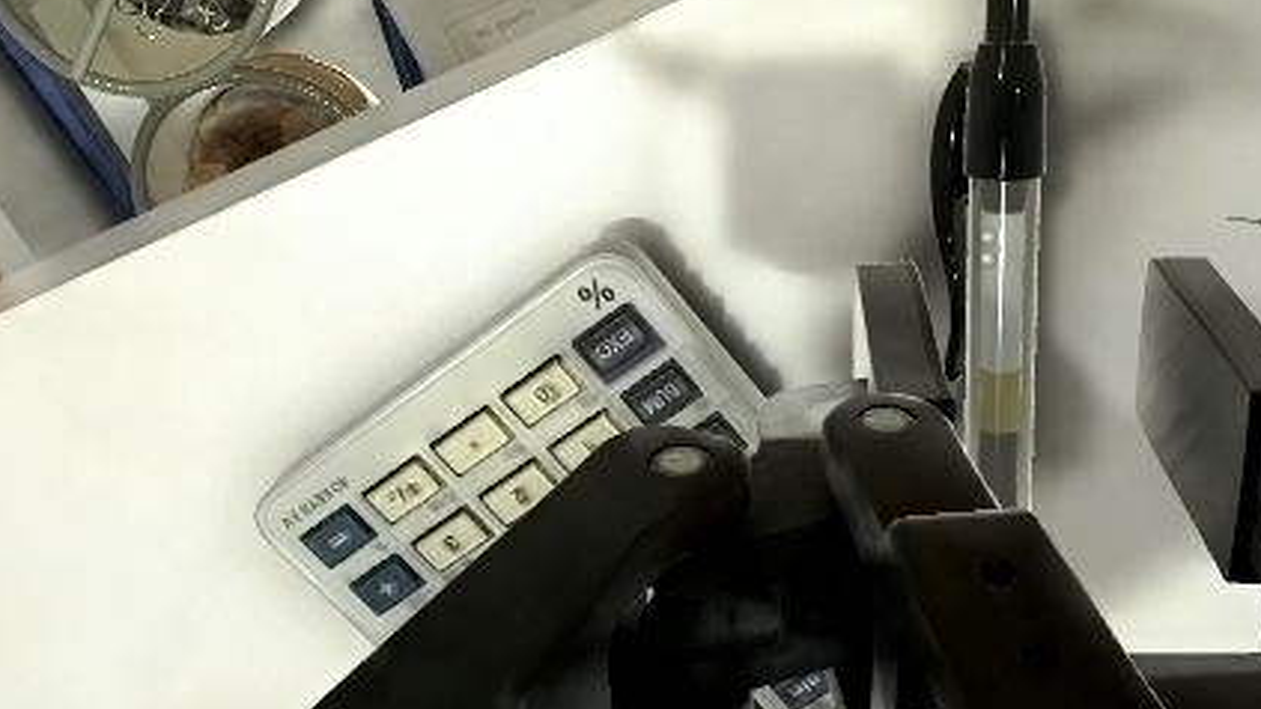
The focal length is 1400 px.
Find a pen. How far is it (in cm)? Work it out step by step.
Location: (994, 335)
Edge pixels: (936, 239), (1037, 239)
Size in the image = 1037 - 936 = 101 px
Physical size ≈ 1.4 cm
Distance from the camera = focal length * physical size / size in the image = 1400 * 1.4 / 101 = 19.4 cm
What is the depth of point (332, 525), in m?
0.203
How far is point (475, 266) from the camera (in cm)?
20.3
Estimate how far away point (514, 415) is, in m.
0.198
